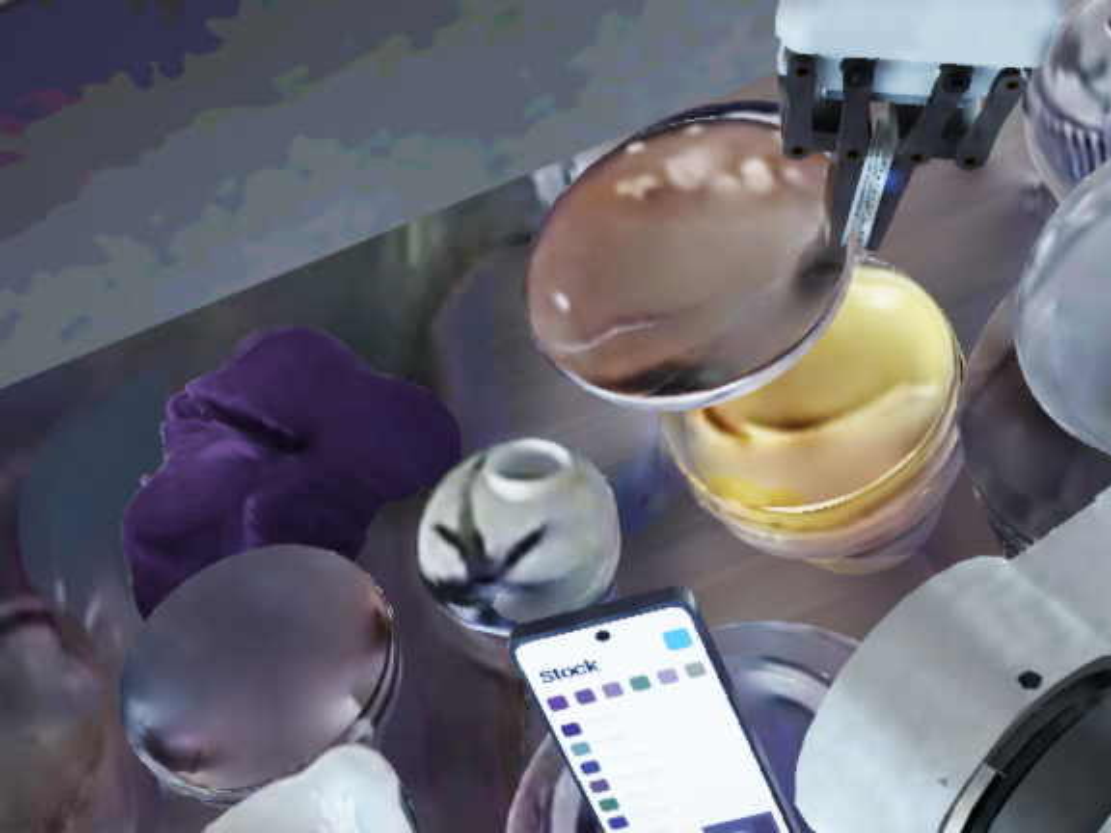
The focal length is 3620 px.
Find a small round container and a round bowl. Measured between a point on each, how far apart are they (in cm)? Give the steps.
Small round container: at (546, 517), depth ≈ 166.8 cm
Round bowl: at (228, 706), depth ≈ 167.4 cm
Gap in the image plane ≈ 17.1 cm
Depth gap = 167.4 - 166.8 = 0.6 cm
Straight-line distance = sqrt(gap in the image plane^2 + depth gap^2) = sqrt(17.1^2 + 0.6^2) = 17.1 cm
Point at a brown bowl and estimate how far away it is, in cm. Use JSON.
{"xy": [672, 274], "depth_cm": 140.2}
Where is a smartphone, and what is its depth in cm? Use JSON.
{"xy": [676, 695], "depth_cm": 139.2}
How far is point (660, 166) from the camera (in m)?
1.416
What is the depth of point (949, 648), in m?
0.767
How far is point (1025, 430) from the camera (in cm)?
158.6
